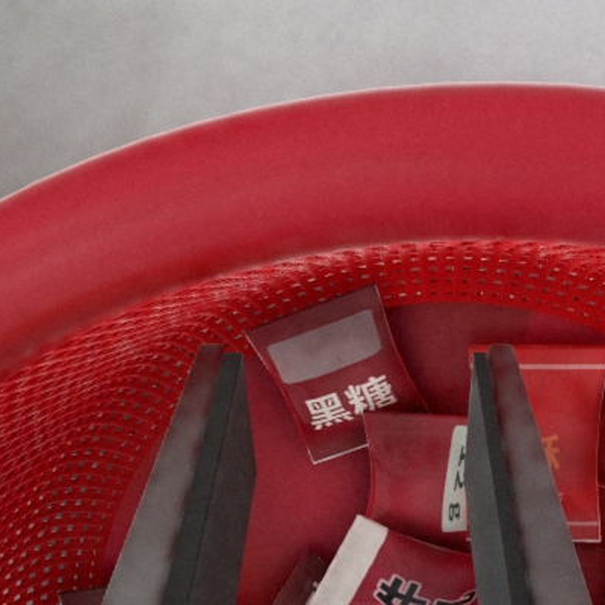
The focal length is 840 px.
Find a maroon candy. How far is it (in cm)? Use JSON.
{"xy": [362, 357], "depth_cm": 23.4}
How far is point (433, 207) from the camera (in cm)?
12.0
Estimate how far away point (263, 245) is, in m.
0.12
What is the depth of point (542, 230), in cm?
12.2
